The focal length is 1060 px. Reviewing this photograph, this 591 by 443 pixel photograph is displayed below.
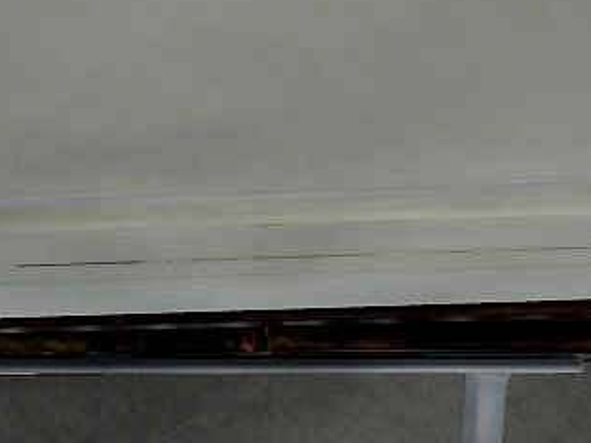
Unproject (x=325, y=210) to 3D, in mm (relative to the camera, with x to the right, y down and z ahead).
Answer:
(5, -2, 174)

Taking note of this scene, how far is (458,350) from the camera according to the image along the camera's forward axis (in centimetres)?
24.5

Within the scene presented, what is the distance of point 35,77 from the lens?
127 millimetres

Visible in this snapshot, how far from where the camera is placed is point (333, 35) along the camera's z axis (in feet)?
0.406

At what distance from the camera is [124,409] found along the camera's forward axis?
42.8 cm

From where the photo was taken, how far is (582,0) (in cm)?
12.1

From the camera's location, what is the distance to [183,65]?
0.419 ft

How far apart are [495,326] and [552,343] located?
13mm

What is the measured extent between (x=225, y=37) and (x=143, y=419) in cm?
32.7

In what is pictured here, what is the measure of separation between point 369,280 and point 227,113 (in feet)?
0.251

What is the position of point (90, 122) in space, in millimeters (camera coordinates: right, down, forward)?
(-27, -13, 141)

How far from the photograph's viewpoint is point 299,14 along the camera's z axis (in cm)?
11.9

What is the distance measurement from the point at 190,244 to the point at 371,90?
0.055 metres

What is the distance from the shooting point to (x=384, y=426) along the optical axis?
438 millimetres

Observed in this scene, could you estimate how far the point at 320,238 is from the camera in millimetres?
183

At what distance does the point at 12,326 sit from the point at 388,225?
3.57 inches

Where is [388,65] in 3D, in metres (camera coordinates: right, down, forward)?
(0.011, -0.019, 0.132)
